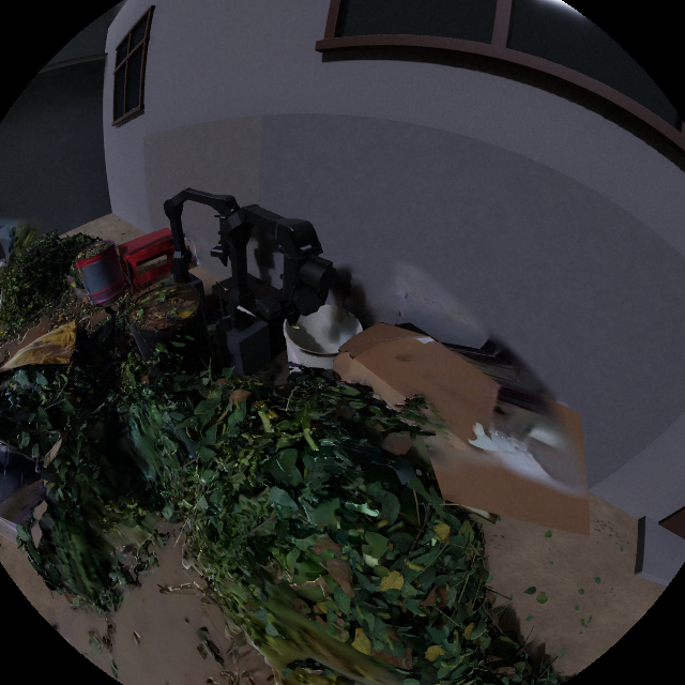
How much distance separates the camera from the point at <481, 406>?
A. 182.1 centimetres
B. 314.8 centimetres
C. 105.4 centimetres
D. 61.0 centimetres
D. 61.0 centimetres
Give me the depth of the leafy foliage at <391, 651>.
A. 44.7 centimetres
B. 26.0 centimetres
B. 26.0 centimetres
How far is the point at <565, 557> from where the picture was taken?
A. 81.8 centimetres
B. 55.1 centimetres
B. 55.1 centimetres
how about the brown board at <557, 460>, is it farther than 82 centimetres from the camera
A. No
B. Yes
A. No
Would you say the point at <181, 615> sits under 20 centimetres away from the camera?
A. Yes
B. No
B. No
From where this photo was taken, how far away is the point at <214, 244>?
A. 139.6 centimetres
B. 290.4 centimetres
A. 139.6 centimetres
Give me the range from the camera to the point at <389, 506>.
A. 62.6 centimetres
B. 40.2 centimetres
B. 40.2 centimetres
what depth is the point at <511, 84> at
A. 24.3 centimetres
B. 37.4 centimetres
B. 37.4 centimetres
